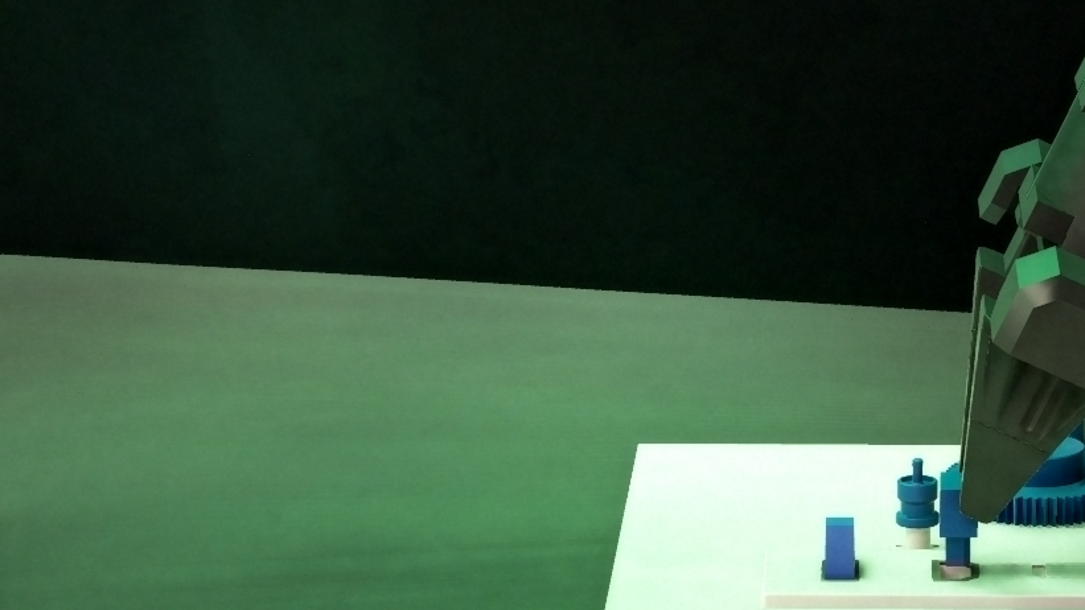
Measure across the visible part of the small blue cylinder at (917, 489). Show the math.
Real span ≈ 2.3 cm
Edges: (917, 458), (917, 528)
Span in the image = 528 - 458 = 70 px
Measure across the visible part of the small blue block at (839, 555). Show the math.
Real span ≈ 2.1 cm
Edges: (839, 517), (839, 579)
Span in the image = 579 - 517 = 62 px
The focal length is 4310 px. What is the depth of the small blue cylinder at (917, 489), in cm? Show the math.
Distance = focal length × real span / span in the image = 4310 × 2.3 / 70 = 141.6 cm
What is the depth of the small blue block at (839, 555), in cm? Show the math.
Distance = focal length × real span / span in the image = 4310 × 2.1 / 62 = 146.0 cm
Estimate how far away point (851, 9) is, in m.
2.15
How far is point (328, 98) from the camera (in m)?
2.23
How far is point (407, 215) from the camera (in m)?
2.24
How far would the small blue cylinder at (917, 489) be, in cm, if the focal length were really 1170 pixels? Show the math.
Distance = focal length × real span / span in the image = 1170 × 2.3 / 70 = 38.4 cm
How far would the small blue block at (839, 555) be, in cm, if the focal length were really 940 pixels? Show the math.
Distance = focal length × real span / span in the image = 940 × 2.1 / 62 = 31.8 cm
